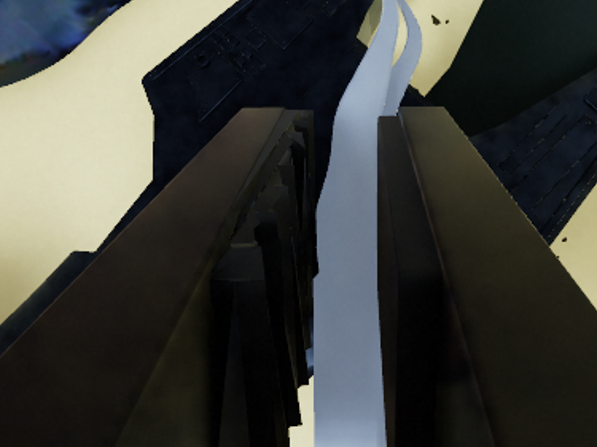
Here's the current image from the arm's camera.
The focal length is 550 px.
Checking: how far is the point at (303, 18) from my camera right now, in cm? Roughly 13.3 centimetres from the viewpoint.
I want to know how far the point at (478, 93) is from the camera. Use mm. Roughly 151 millimetres from the viewpoint.
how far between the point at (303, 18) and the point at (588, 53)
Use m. I get 0.081 metres.
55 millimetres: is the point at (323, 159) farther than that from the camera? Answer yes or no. Yes.
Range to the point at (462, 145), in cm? It's roughly 5.9 centimetres from the lens.
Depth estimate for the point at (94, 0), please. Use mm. Estimated at 168 millimetres.
